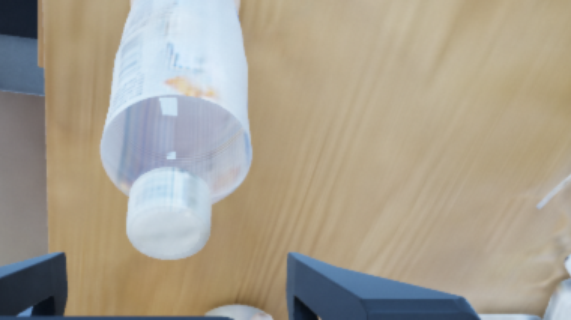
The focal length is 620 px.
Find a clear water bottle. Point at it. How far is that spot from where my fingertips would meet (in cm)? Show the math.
Where the fingertips would meet: pixel (176, 273), depth ≈ 18.0 cm
Clear water bottle: pixel (193, 41), depth ≈ 25.9 cm
Ahead = object depth - fingertip depth = 25.9 - 18.0 = 7.9 cm
Right of the fingertips ≈ 0.3 cm
Down from the fingertips ≈ -7.5 cm
Distance = sqrt(ahead^2 + right^2 + down^2) = sqrt(7.9^2 + 0.3^2 + (-7.5)^2) = 10.9 cm
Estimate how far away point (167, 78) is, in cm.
23.7
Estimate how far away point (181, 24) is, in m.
0.268
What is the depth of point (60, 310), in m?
0.172
